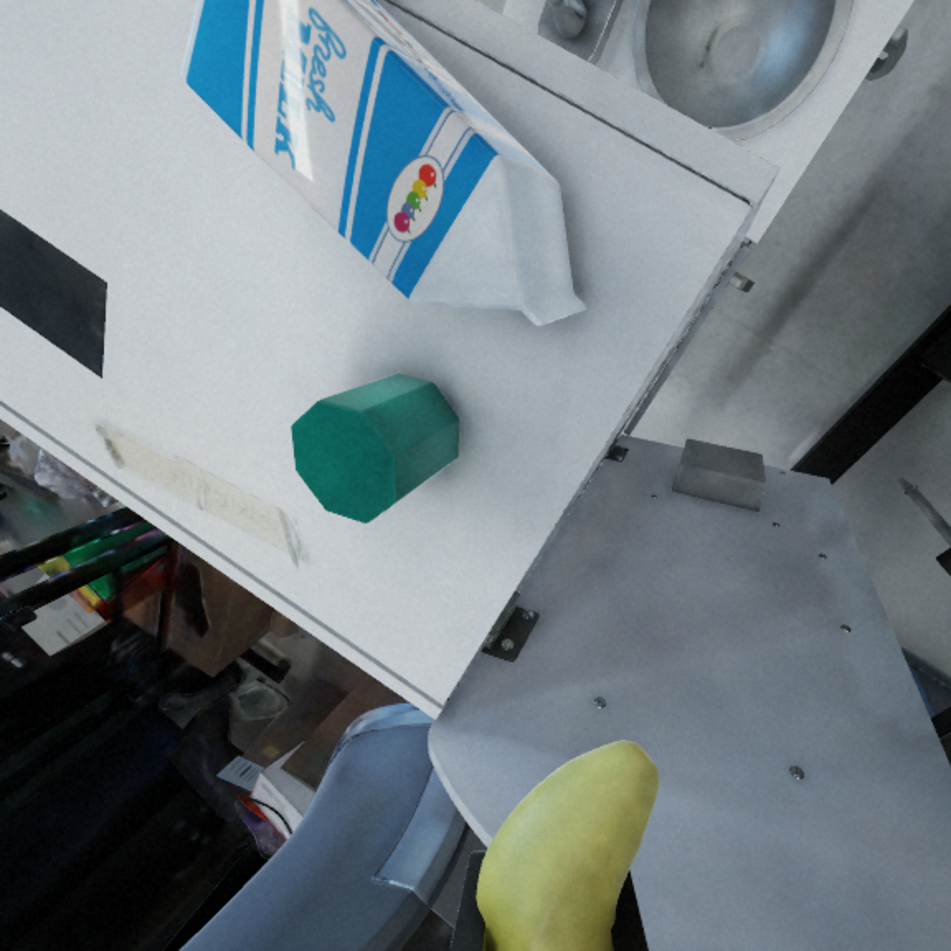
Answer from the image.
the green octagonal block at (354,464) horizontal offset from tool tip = left by 5.8 cm
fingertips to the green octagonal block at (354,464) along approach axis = 1.8 cm
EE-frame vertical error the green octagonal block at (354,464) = up by 11.1 cm
